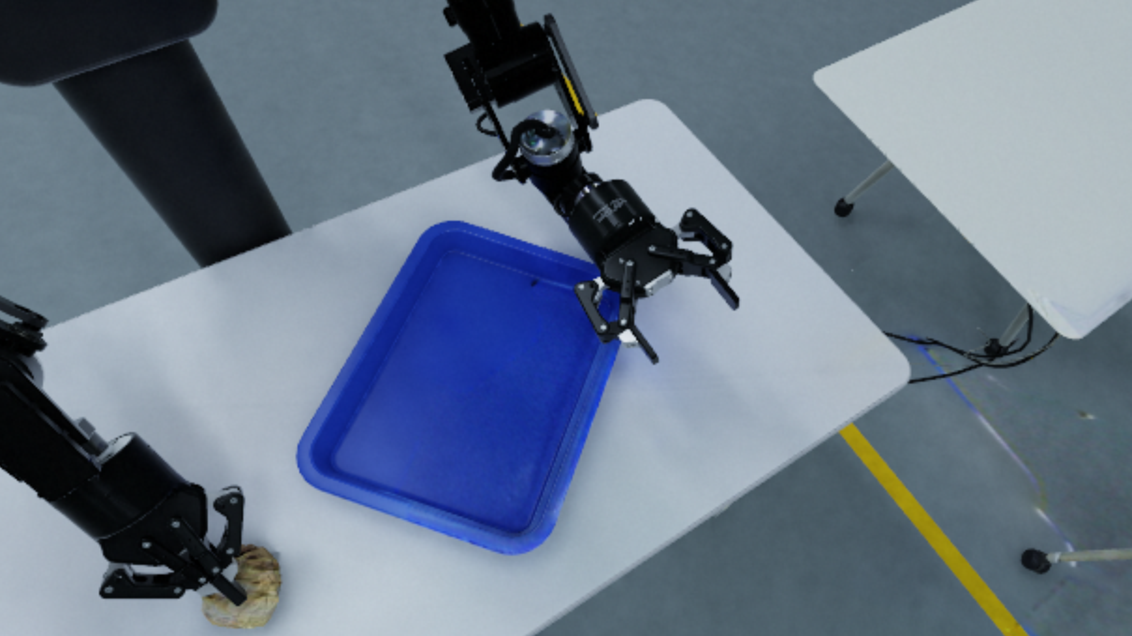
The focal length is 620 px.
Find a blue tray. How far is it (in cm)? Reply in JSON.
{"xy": [433, 378], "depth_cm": 74.2}
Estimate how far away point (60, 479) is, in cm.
44.2
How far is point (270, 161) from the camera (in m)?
1.803
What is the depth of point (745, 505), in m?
1.492
